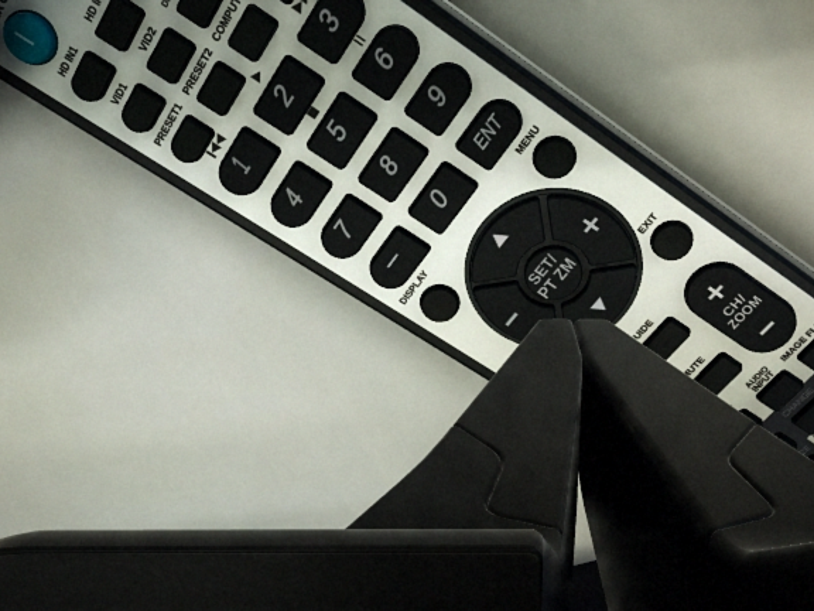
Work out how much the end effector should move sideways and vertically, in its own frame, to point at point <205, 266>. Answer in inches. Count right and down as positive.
[-2.6, +0.7]
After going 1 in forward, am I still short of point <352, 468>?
yes
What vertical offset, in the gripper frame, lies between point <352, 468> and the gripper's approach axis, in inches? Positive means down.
+2.6
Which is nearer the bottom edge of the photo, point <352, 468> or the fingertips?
point <352, 468>
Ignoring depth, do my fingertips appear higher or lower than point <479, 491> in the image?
higher
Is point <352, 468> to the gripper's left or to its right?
left
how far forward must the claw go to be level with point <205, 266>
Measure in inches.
2.5
